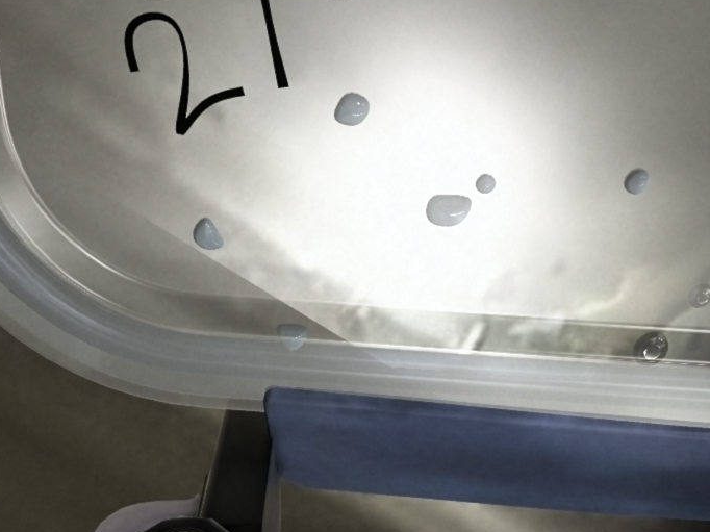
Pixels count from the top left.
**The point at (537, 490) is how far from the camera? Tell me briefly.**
It's about 147 mm away.

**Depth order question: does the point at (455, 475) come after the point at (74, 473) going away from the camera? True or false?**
false

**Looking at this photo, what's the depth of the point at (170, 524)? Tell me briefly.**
115 mm from the camera.

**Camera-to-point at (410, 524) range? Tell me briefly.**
261 mm or so.

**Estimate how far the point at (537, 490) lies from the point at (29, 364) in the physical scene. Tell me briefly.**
Straight line: 124 mm.

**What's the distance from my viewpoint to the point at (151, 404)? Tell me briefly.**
Approximately 242 mm.

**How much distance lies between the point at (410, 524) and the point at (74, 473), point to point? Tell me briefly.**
Best guess: 81 mm.

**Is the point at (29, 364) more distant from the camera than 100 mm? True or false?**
true

